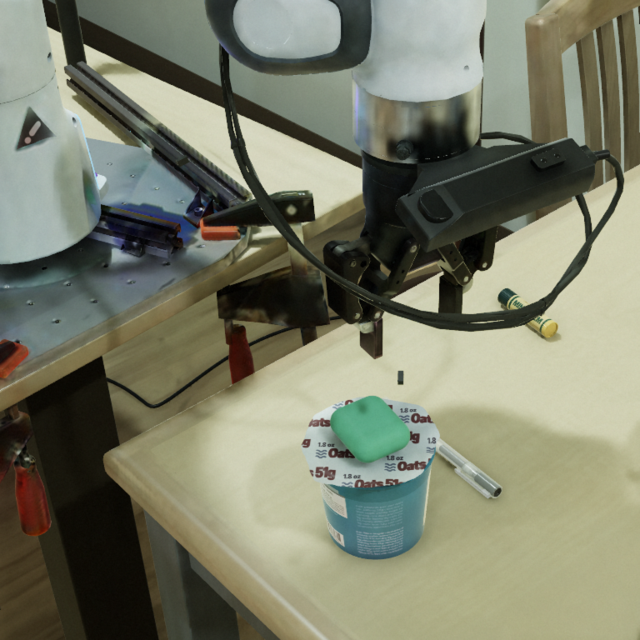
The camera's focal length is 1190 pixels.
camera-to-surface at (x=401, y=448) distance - 2.7 ft
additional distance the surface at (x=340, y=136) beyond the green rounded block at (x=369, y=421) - 6.6 ft
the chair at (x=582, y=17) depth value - 4.9 ft
